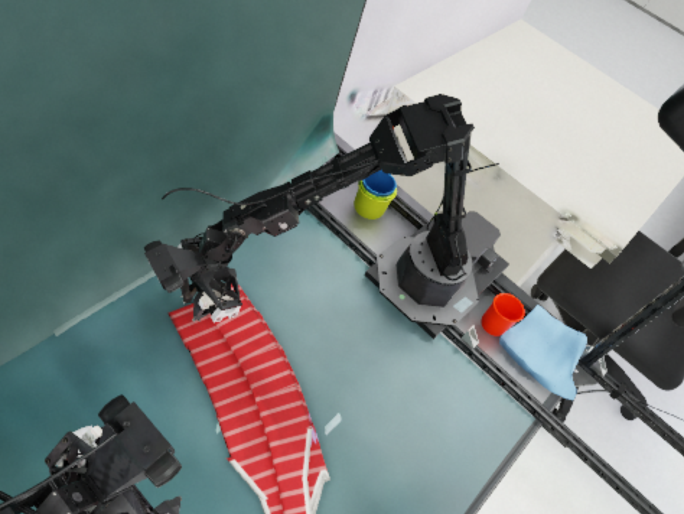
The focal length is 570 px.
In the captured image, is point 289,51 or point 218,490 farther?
point 289,51

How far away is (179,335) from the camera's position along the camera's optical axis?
0.980 m

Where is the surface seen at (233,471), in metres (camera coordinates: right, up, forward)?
(-0.167, -0.327, 0.874)

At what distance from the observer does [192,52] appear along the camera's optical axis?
81.3 cm

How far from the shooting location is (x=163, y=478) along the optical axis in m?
0.499

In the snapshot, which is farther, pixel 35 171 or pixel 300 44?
pixel 300 44

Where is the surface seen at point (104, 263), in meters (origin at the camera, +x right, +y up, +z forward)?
(-0.409, -0.011, 0.969)

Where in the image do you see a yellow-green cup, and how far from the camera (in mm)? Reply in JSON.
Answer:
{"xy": [374, 205], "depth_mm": 1204}

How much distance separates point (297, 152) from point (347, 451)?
2.019ft

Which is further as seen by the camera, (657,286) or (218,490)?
(657,286)

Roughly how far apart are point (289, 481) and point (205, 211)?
0.518 meters

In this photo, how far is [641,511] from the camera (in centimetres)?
99.6

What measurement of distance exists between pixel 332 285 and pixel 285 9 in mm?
504

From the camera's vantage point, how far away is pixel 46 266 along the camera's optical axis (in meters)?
0.872

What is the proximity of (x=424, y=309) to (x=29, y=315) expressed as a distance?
68.6cm

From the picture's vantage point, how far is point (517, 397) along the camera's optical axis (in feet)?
3.498

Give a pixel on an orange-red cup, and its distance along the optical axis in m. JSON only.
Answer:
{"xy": [504, 312], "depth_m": 1.158}

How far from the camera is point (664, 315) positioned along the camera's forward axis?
5.473 feet

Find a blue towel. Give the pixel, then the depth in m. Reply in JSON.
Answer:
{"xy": [553, 351], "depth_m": 1.128}

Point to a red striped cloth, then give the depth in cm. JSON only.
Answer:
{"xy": [272, 461], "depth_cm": 89.2}

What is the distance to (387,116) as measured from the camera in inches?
32.40
